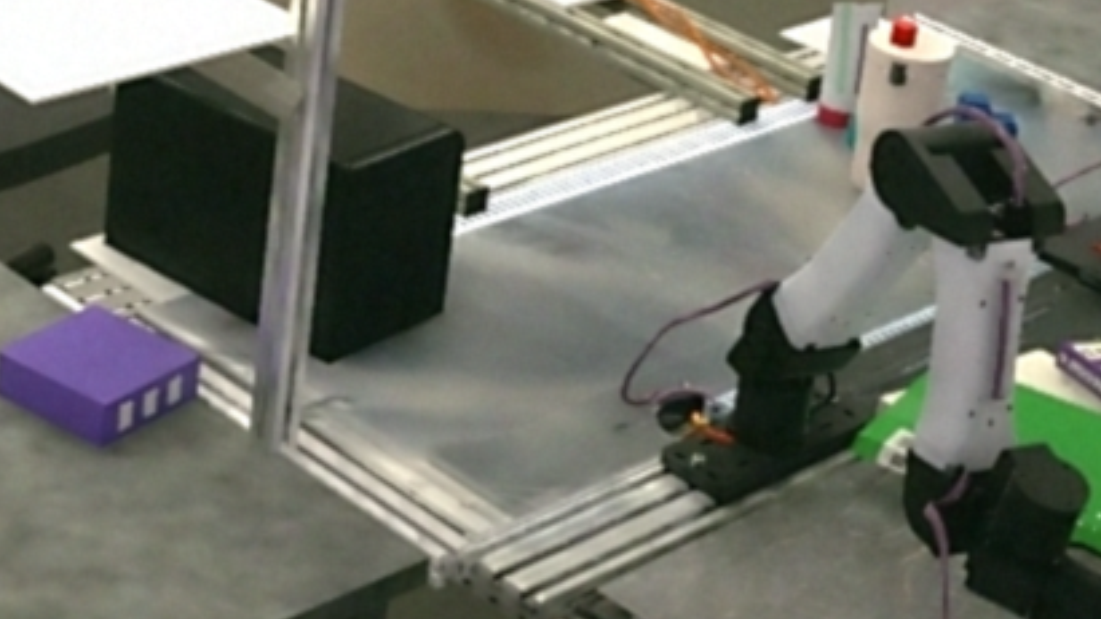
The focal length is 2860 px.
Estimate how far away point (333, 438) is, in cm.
234.0
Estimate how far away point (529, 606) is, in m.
2.173
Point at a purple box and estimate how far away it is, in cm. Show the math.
Pixel: (60, 379)
Edges: (23, 337), (171, 411)
Apparent size = √((171 − 23)² + (411 − 337)²) = 165 px
Actual size ≈ 13.7 cm
Distance from the camera = focal length × actual size ÷ apparent size = 2860 × 13.7 ÷ 165 = 237.5 cm
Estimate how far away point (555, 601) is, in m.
2.175
